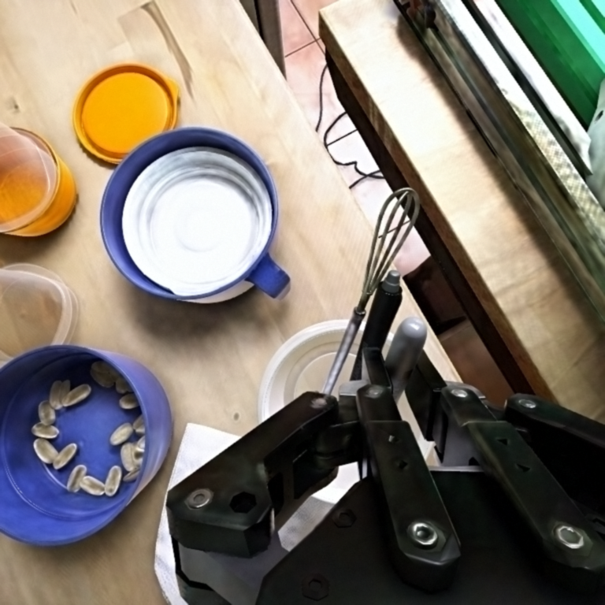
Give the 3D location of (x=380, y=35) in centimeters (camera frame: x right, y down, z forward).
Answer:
(7.1, -24.1, 34.1)

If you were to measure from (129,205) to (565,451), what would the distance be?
25.1cm

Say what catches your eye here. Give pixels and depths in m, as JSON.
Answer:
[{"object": "blue cup", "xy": [174, 138], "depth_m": 0.236}, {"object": "black pen", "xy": [382, 313], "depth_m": 0.168}, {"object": "slim metallic utensil", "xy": [334, 377], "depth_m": 0.205}, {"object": "grey marker", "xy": [416, 329], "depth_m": 0.123}]

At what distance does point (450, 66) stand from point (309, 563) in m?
0.371

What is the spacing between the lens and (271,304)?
265 millimetres

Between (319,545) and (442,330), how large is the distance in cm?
56.5

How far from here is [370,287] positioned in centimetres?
17.2

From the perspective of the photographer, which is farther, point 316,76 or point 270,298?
point 316,76

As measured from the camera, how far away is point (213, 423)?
255 mm

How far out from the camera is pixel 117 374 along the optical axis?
0.254 m

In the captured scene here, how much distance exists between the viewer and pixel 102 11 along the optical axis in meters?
0.303

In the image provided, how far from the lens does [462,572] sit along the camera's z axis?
6.8 centimetres

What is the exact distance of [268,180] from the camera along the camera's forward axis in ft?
0.748

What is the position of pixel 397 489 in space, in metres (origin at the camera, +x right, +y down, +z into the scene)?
(0.020, 0.039, 0.078)

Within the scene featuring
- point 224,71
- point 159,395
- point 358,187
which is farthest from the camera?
point 358,187

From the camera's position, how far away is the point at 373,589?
65 mm

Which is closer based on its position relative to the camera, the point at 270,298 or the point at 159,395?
the point at 159,395

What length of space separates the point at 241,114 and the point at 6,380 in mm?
236
